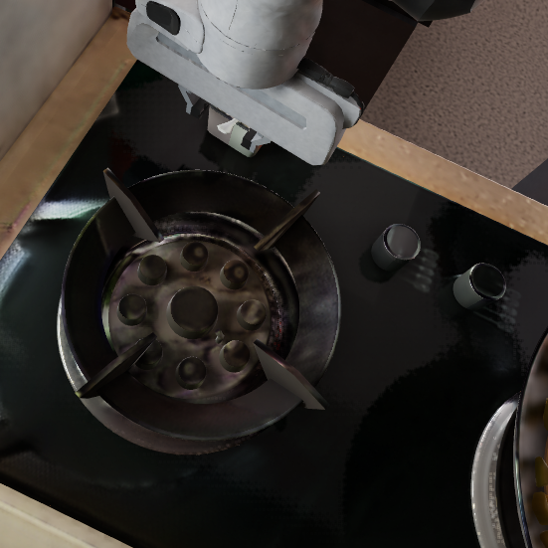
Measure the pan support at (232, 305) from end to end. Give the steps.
True size: about 23.9 cm
Edge pixels: (60, 302), (340, 308)
Size in pixels = sqrt((340 - 60)^2 + (308 - 302)^2) = 280 px
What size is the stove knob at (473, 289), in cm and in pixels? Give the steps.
True size: about 5.0 cm
Edge pixels: (456, 299), (502, 273)
Size in pixels = sqrt((502 - 456)^2 + (299 - 273)^2) = 53 px
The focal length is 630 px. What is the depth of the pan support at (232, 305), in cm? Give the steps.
Depth = focal length * true size / size in pixels = 630 * 23.9 / 280 = 53.8 cm
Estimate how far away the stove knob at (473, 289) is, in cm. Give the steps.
Depth = focal length * true size / size in pixels = 630 * 5.0 / 53 = 59.4 cm
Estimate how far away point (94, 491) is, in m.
0.499
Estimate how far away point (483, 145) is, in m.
1.724
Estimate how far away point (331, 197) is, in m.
0.655
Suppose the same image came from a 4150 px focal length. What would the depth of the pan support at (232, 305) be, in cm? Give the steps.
Depth = focal length * true size / size in pixels = 4150 * 23.9 / 280 = 354.2 cm
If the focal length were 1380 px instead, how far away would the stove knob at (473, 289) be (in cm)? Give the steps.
Depth = focal length * true size / size in pixels = 1380 * 5.0 / 53 = 130.2 cm
